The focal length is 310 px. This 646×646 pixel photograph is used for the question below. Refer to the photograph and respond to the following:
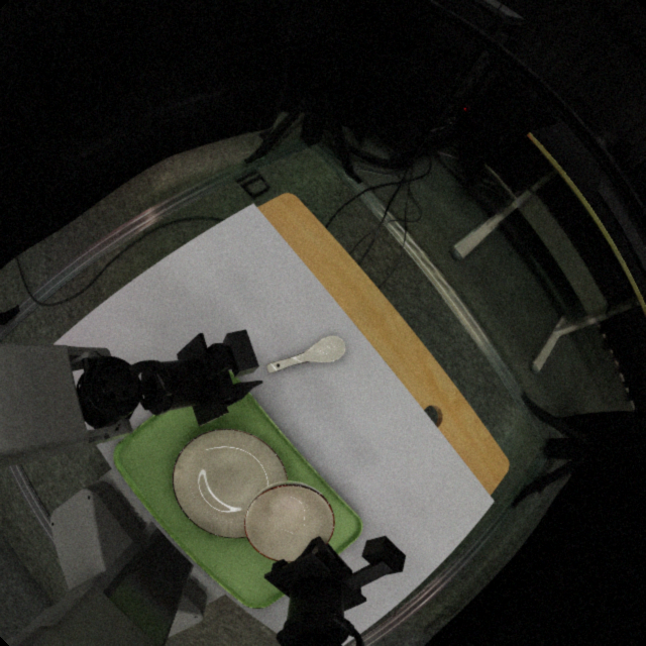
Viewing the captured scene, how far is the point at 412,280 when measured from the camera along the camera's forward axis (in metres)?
1.34

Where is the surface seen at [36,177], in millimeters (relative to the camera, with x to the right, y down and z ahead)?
(-1119, -570, 747)

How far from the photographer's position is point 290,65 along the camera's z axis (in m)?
1.17

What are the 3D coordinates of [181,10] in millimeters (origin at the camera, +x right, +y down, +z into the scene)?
(-502, -1105, 610)

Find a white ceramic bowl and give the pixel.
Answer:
[285, 526]

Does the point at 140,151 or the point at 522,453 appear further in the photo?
the point at 522,453

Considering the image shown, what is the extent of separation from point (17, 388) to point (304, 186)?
1.40 meters

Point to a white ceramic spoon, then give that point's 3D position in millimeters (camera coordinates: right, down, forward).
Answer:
(333, 352), at (18, 51, 525)

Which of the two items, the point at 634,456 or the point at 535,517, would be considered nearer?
the point at 634,456

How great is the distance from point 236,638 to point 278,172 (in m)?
2.09

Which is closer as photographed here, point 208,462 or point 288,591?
point 288,591

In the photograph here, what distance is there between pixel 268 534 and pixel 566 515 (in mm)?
1414

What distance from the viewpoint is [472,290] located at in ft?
4.62

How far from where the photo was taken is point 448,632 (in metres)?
0.78

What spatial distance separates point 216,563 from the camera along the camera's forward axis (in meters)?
0.39

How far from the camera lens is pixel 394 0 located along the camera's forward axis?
767 millimetres

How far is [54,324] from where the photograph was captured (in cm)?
94.5

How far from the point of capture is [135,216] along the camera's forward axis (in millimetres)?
1146

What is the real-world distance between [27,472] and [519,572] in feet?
6.93
